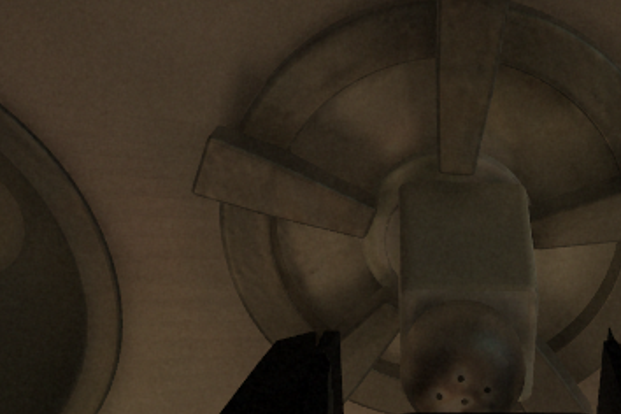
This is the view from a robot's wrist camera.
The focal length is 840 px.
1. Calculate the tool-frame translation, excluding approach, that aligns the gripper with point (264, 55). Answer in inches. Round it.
Go 2 in left and 2 in up.
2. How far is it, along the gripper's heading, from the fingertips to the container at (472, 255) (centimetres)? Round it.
Roughly 2 cm.
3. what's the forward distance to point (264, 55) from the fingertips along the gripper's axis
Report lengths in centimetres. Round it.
Close to 8 cm.
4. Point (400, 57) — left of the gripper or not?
yes
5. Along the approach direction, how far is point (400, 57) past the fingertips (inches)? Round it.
Point (400, 57): 3 in.
